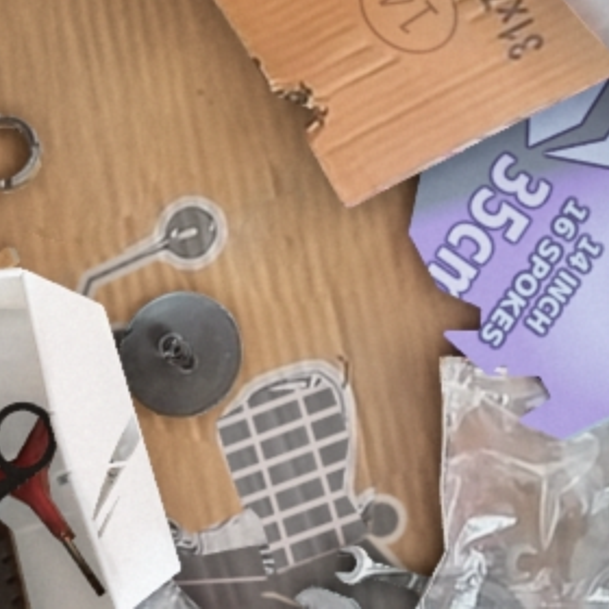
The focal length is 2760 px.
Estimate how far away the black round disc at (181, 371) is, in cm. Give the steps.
True span ≈ 6.1 cm
Edges: (181, 291), (181, 419)
Span in pixels = 419 − 291 = 128 px
Depth = focal length × true span / span in pixels = 2760 × 6.1 / 128 = 131.5 cm
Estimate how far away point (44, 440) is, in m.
1.282
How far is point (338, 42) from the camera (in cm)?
131.7
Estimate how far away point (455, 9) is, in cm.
132.0
